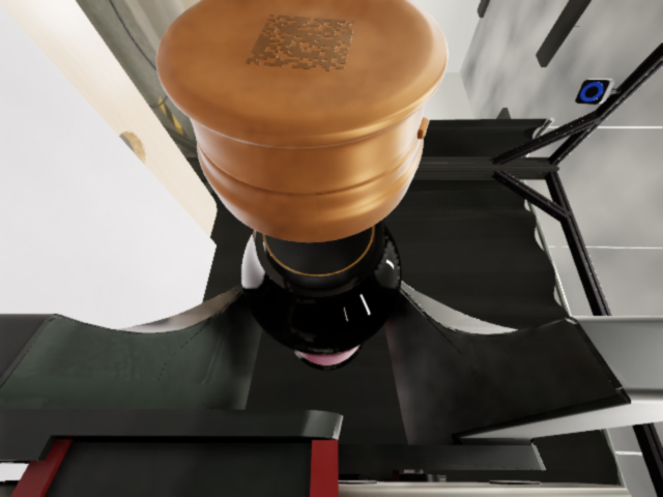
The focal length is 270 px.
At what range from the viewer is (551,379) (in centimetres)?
3.9

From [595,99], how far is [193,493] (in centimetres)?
144.7

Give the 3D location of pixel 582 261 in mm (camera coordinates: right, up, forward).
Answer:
(1061, -55, 1132)

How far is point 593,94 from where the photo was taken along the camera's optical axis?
3.144ft

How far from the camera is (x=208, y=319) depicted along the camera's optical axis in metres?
0.081

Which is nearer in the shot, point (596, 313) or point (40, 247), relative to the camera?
point (40, 247)

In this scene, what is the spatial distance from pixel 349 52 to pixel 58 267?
35.4 cm

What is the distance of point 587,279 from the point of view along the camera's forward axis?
110.4 centimetres

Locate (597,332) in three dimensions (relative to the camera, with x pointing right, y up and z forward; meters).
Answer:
(0.034, -0.011, 0.034)

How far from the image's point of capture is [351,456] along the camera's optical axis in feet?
0.217

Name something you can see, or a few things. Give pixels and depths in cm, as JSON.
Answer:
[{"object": "soy sauce bottle", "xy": [327, 258], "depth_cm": 6.0}]

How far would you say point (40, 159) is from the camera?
0.245 m

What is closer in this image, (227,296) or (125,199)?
(227,296)

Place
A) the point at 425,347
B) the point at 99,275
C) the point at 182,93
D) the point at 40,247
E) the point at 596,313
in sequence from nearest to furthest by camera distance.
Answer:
the point at 182,93 < the point at 425,347 < the point at 40,247 < the point at 99,275 < the point at 596,313

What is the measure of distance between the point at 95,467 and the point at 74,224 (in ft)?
1.151

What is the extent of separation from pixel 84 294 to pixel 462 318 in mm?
371

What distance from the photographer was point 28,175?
0.236 m

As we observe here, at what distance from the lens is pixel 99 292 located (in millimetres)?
307
